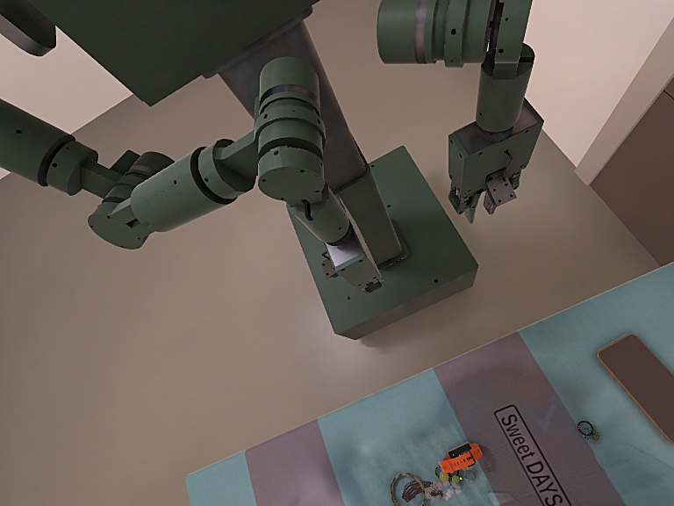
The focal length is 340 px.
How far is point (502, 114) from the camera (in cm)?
33.5
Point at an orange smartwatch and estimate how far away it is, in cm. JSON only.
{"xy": [469, 452], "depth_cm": 56.2}
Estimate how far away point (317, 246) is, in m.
1.321
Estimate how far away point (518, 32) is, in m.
0.251
